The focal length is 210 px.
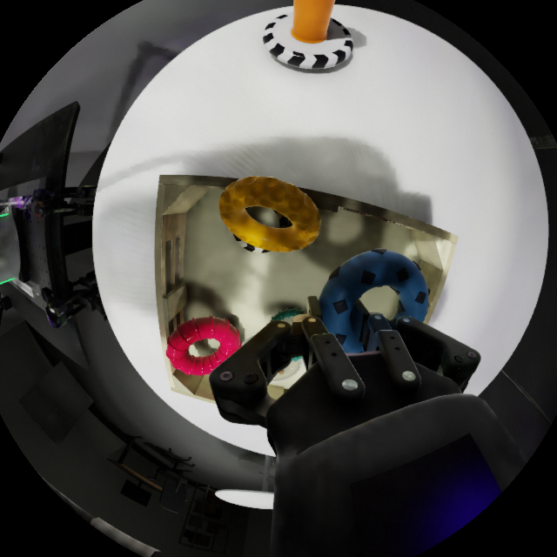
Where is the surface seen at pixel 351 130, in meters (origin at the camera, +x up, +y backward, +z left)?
(0.160, -0.182, -0.078)

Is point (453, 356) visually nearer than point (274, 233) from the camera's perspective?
Yes

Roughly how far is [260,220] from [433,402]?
0.697ft

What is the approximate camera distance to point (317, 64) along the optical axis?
14.1cm

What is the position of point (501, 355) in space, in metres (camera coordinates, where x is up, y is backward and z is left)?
(-0.177, -0.271, -0.512)

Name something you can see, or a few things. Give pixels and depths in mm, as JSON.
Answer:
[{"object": "red ring", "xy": [181, 339], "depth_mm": 205}, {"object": "toy", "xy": [312, 48], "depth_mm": 128}, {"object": "dimpled ring", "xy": [238, 218], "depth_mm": 174}]

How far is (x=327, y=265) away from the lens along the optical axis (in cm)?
23.0

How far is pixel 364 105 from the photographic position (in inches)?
6.68

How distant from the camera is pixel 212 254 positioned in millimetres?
234

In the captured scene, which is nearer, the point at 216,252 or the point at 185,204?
the point at 185,204

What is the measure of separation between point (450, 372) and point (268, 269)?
197 millimetres

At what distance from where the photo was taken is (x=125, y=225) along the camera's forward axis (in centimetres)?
23.1

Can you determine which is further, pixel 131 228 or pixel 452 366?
pixel 131 228

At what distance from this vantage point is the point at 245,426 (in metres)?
0.348

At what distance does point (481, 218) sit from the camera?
0.195 metres

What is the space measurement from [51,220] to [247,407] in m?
0.481

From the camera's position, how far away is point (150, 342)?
0.292 meters
